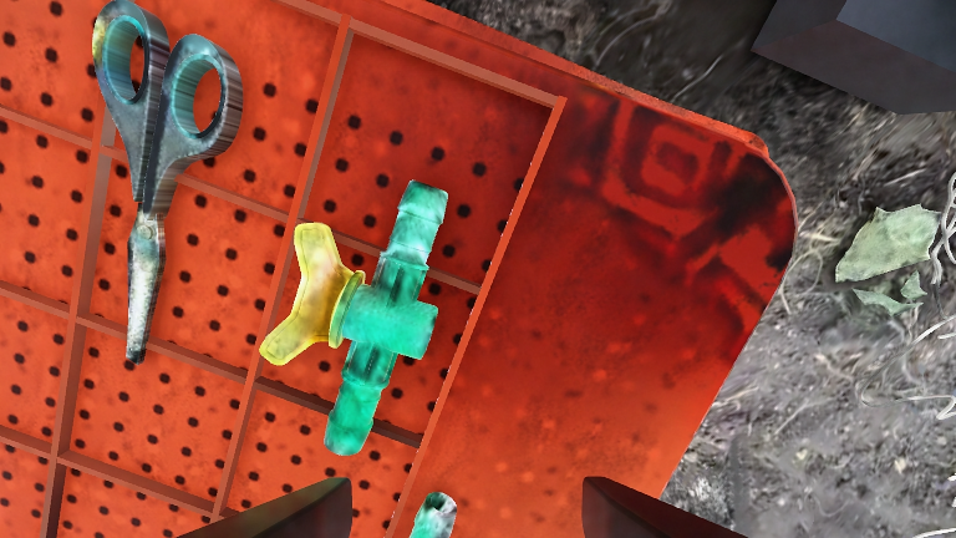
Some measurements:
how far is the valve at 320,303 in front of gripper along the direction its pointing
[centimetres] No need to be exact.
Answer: 6 centimetres
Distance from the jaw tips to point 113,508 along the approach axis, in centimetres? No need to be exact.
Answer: 10 centimetres
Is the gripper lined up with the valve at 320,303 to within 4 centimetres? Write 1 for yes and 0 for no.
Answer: 0
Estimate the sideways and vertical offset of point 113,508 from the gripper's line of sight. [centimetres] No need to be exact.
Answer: Left: 17 centimetres, down: 8 centimetres
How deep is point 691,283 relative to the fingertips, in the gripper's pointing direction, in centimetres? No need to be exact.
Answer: 7 centimetres
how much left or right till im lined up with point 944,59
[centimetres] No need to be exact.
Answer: Right: 29 centimetres
